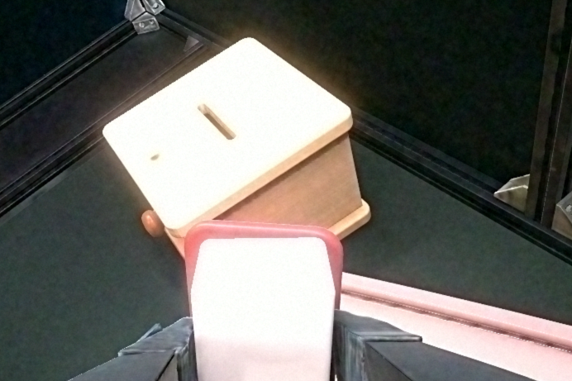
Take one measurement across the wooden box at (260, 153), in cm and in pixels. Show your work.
Actual size ≈ 14.9 cm
Endpoints: (149, 203), (351, 113)
Size in the image = √((351 - 149)² + (203 - 113)²) = 221 px
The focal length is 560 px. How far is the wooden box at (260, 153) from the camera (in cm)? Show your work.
Depth = focal length · actual size / size in the image = 560 · 14.9 / 221 = 37.8 cm
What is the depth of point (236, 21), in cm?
61.7
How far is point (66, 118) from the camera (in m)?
0.707
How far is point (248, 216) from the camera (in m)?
0.403
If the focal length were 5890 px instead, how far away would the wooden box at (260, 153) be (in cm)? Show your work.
Depth = focal length · actual size / size in the image = 5890 · 14.9 / 221 = 397.1 cm
